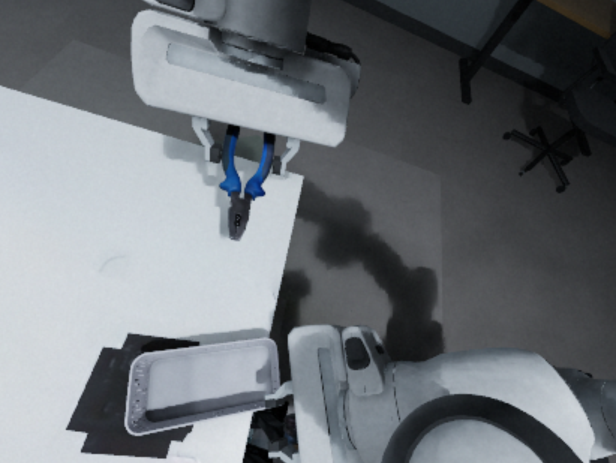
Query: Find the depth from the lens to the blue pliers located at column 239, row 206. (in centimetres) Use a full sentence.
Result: In camera coordinates, the blue pliers located at column 239, row 206 have a depth of 30 centimeters.
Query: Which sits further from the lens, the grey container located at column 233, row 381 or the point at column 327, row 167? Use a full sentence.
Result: Out of the point at column 327, row 167 and the grey container located at column 233, row 381, the one further from the camera is the point at column 327, row 167.
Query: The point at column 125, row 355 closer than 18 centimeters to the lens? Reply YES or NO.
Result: NO.
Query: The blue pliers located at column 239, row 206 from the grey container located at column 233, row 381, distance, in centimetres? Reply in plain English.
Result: Straight-line distance, the blue pliers located at column 239, row 206 to the grey container located at column 233, row 381: 26 centimeters.
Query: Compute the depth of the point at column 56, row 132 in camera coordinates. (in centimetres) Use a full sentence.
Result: In this image, the depth of the point at column 56, row 132 is roughly 52 centimeters.
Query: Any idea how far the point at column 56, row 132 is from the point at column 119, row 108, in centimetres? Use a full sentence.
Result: Between the point at column 56, row 132 and the point at column 119, row 108, the distance is 117 centimeters.
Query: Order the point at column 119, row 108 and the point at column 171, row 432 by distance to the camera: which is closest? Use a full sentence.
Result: Of the point at column 119, row 108 and the point at column 171, row 432, the one in front from the camera's view is the point at column 171, row 432.
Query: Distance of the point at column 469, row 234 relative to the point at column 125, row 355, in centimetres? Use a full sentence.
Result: The segment joining the point at column 125, row 355 and the point at column 469, row 234 has a length of 177 centimeters.
